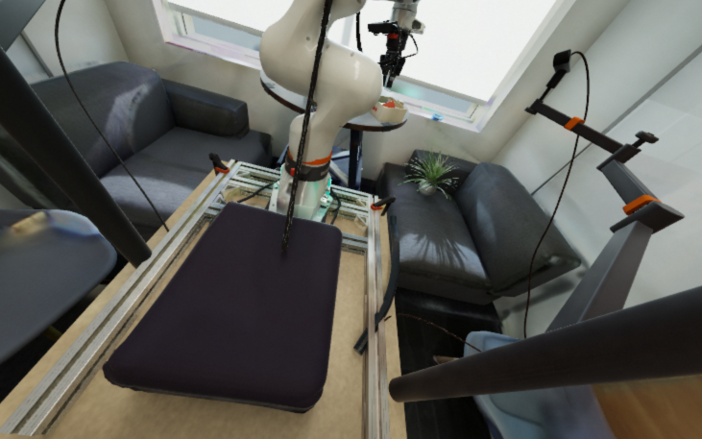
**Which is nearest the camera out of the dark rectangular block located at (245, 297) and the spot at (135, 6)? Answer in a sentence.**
I'd say the dark rectangular block located at (245, 297).

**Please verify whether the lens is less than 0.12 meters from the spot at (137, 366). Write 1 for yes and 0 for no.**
0

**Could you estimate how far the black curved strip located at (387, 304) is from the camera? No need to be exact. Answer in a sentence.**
I'd estimate 0.5 meters.

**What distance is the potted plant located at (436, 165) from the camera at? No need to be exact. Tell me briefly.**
Approximately 1.7 meters.

